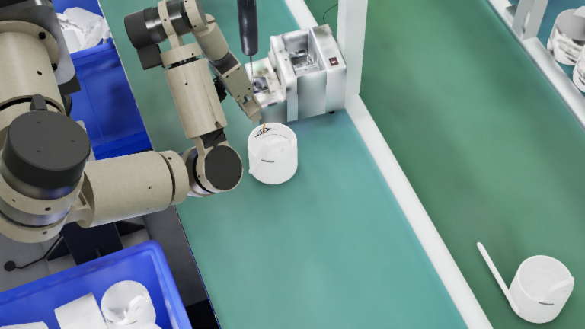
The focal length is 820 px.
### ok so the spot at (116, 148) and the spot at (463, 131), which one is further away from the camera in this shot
The spot at (116, 148).

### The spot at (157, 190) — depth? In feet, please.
4.2 ft.

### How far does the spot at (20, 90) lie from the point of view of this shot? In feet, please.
3.8 ft.

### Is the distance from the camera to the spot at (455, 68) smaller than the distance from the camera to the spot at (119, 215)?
No.

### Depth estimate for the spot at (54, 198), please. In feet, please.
3.6 ft.

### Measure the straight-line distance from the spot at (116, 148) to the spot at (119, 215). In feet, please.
3.3 ft.

